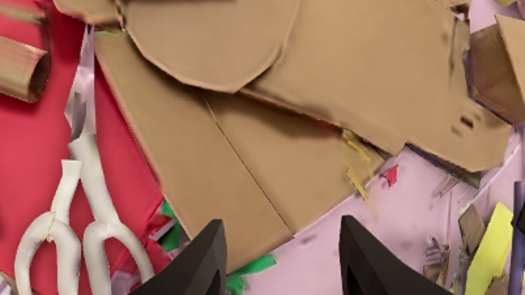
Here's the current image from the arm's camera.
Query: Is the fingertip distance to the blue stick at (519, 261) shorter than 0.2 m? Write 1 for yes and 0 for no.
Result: 1
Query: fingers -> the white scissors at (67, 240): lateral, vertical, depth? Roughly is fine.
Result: 0.12 m to the left, 0.08 m down, 0.06 m forward
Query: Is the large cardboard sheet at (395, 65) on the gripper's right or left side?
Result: right
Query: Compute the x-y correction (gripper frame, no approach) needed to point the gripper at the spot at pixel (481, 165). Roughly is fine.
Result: 0.20 m to the right, 0.11 m down
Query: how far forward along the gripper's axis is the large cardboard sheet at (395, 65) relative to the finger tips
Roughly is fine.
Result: 0.23 m
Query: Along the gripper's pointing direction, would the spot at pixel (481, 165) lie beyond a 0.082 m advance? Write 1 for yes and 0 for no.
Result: 1
